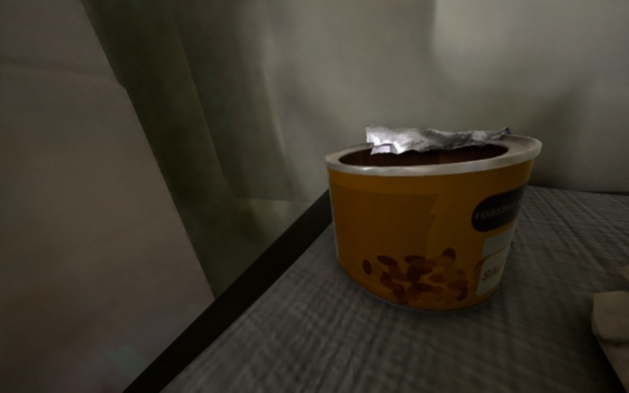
Looking at the food cup near x=435, y=255 and point x=442, y=86, the camera sits closer to the food cup near x=435, y=255.
Point x=91, y=277 and point x=345, y=339 differ in depth, and the closer of them is point x=345, y=339.
The distance from the camera to point x=204, y=321 is 0.090 metres.
Point x=291, y=259 is more remote from the camera than point x=357, y=349 by 0.056 metres.
